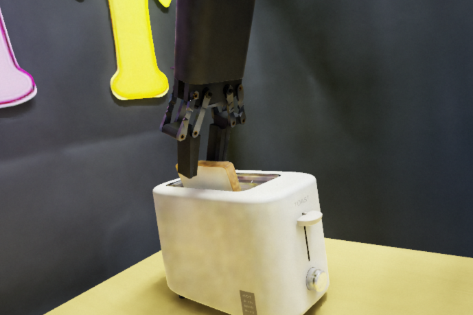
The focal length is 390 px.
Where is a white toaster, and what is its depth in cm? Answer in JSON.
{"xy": [285, 273], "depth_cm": 43.9}
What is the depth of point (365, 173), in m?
1.094
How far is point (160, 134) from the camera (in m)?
0.899
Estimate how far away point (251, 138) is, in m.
1.198
